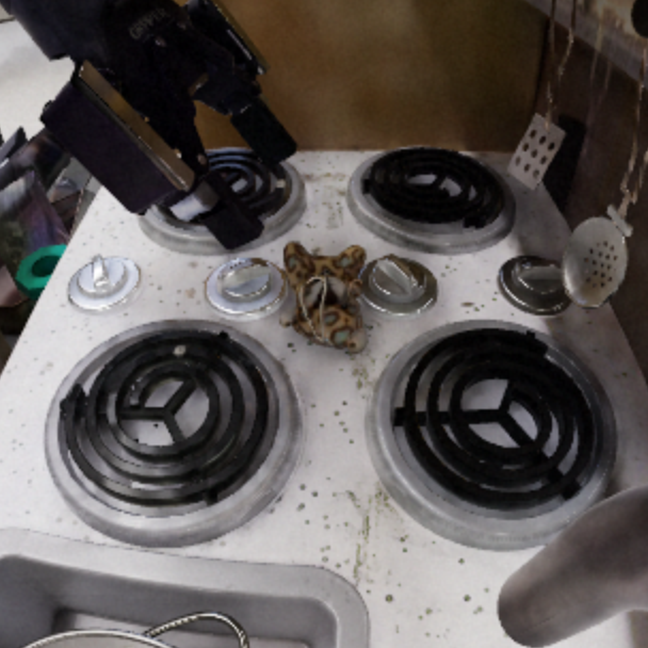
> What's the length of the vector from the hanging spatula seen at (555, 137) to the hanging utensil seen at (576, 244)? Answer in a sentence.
The hanging spatula seen at (555, 137) and the hanging utensil seen at (576, 244) are 76 mm apart.
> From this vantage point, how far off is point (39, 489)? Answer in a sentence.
In this image, the depth of point (39, 489) is roughly 228 mm.
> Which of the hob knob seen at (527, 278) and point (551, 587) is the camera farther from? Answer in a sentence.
Comparing how far the hob knob seen at (527, 278) and point (551, 587) are from the camera, the farther is the hob knob seen at (527, 278).
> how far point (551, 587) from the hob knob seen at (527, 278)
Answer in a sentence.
The 3D distance between point (551, 587) and the hob knob seen at (527, 278) comes to 270 mm.
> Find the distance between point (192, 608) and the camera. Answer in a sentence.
From the lens, point (192, 608) is about 220 mm away.
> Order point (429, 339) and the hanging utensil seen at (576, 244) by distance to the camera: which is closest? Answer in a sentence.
Of point (429, 339) and the hanging utensil seen at (576, 244), the one in front from the camera's view is the hanging utensil seen at (576, 244).
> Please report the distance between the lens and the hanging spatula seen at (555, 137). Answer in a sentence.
The camera sees the hanging spatula seen at (555, 137) at a depth of 279 mm.
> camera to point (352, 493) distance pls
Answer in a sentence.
The camera sees point (352, 493) at a depth of 238 mm.
